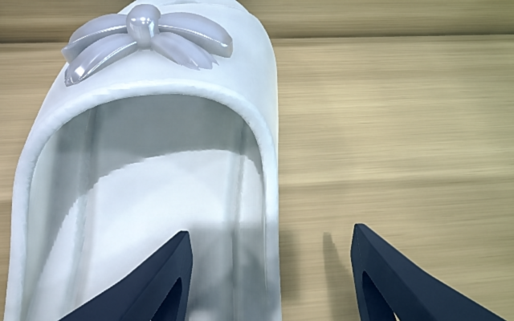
<question>What 3D move, in the hand's own frame, puts the fingertips on the point at column 151, row 22?
(A) 3.8 centimeters left; 6.5 centimeters up; 2.5 centimeters forward (B) 3.8 centimeters right; 6.5 centimeters down; 2.5 centimeters forward (C) 3.8 centimeters right; 6.5 centimeters up; 2.5 centimeters forward (D) 3.8 centimeters left; 6.5 centimeters down; 2.5 centimeters forward</question>
<answer>A</answer>
<question>Is the point at column 173, row 136 within a radius of 4 centimeters around the gripper fingertips?
(A) No (B) Yes</question>
<answer>A</answer>
<question>How much does the wrist need to advance for the fingertips to be even with the point at column 308, row 124?
(A) 9.2 centimeters (B) 4.4 centimeters</question>
<answer>A</answer>
